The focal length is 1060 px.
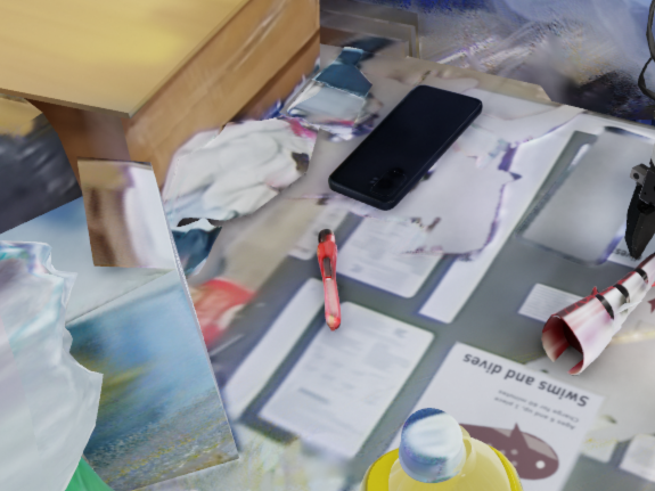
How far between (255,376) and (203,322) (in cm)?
8.1

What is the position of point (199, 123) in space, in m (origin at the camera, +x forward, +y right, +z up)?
(1.003, -0.121, 0.115)

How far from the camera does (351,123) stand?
106.9cm

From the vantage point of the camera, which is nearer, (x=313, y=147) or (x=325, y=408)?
(x=325, y=408)

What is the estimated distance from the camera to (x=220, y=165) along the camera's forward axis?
1003mm

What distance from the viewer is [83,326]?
668 mm

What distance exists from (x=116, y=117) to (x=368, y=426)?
34.6cm

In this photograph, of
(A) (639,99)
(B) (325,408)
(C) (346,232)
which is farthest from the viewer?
(A) (639,99)

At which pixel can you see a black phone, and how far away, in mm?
[419,146], 1016 mm

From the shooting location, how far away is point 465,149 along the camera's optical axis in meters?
1.02

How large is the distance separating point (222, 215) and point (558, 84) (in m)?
0.37

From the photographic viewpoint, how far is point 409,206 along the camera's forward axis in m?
0.98

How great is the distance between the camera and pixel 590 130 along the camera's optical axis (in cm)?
100.9

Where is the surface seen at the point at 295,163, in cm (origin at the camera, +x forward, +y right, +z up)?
(102.7, -3.1, 7.9)

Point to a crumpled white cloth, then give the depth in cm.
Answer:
(251, 163), 101.4 cm

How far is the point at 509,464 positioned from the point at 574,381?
0.21m

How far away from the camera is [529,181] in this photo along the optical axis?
0.97 metres

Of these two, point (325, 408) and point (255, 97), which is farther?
point (255, 97)

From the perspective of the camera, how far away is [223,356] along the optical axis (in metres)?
0.89
